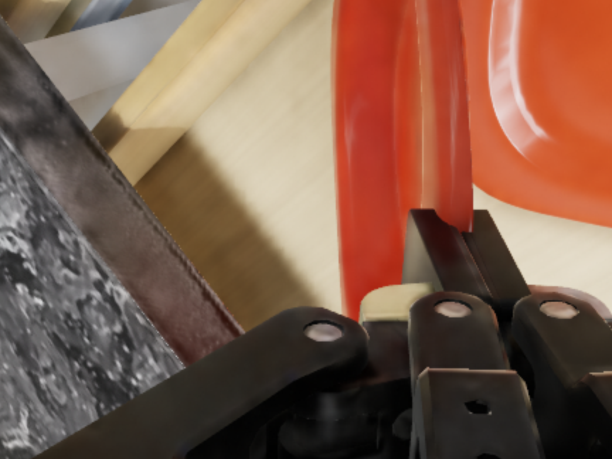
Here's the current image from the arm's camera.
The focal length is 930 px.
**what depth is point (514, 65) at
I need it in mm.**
about 389 mm

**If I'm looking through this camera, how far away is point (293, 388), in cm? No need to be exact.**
about 11 cm

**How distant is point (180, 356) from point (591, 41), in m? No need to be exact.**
about 0.20 m

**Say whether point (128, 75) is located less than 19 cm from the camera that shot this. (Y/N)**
N

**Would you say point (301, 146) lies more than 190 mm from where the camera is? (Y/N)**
Y

